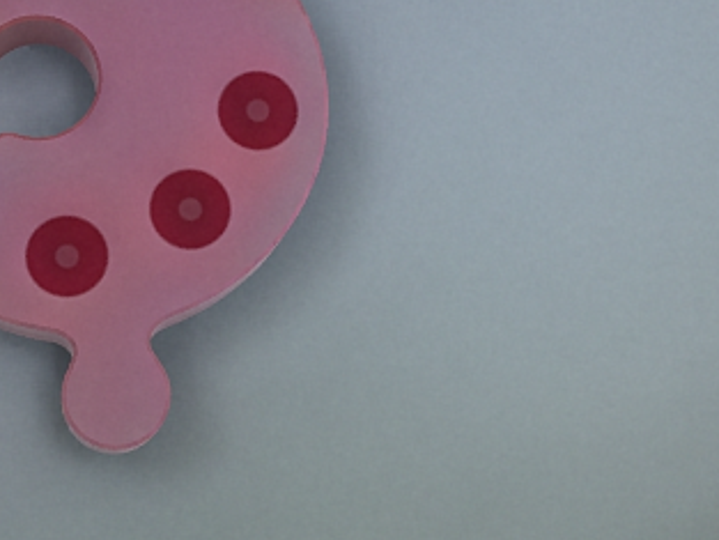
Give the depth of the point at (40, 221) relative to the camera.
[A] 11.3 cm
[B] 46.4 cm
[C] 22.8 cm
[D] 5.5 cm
C
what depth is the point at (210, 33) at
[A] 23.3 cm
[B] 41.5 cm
A
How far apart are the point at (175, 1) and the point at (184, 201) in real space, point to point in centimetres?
2.2 cm
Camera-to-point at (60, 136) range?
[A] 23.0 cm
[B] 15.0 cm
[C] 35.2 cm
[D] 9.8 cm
A
